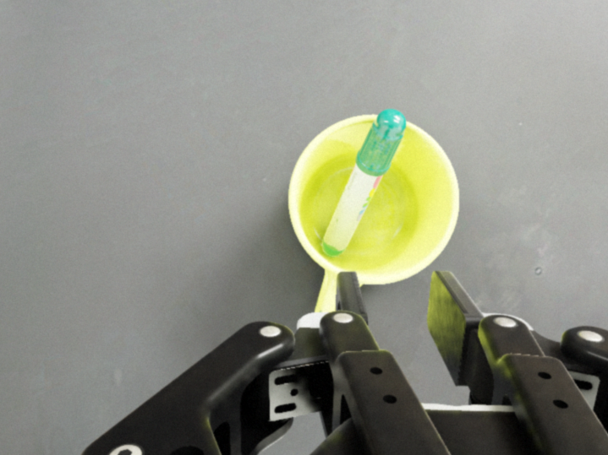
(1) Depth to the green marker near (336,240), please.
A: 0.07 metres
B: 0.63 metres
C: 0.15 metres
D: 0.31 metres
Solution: D
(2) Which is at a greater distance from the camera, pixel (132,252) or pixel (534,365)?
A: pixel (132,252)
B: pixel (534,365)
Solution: A
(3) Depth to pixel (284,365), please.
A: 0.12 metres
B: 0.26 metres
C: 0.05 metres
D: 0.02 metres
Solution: A
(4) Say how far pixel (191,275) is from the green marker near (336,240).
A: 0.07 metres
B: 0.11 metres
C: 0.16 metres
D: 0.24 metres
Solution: B
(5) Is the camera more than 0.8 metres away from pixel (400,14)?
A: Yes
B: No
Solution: B
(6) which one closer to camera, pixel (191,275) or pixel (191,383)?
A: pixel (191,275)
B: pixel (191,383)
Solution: B
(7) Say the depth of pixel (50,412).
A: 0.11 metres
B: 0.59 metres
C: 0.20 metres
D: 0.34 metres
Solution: D
